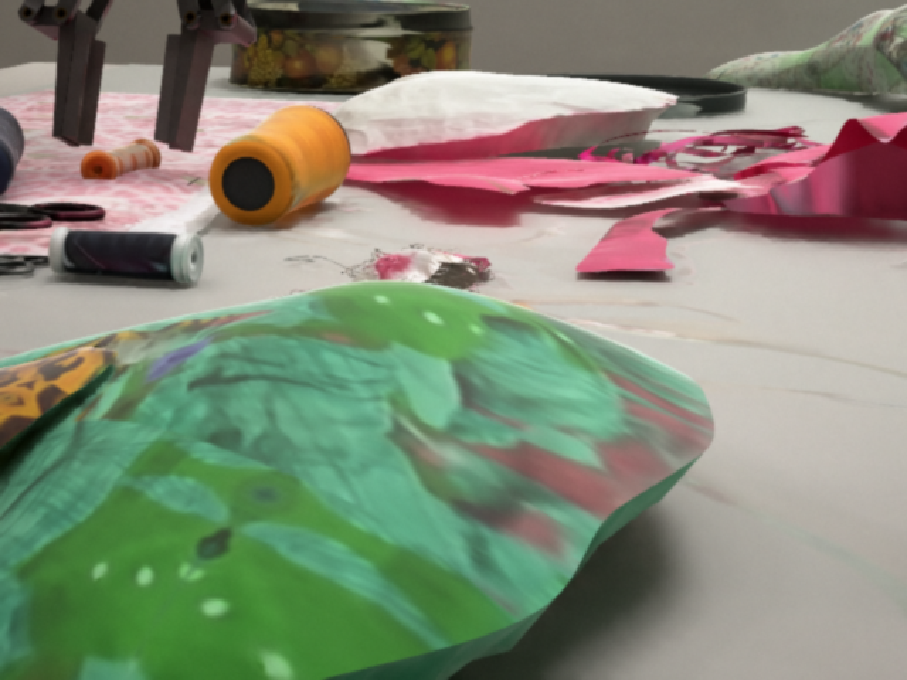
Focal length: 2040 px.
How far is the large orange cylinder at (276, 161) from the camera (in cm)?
96.5
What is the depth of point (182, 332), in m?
0.555
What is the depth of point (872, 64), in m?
1.511
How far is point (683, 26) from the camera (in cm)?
211.5
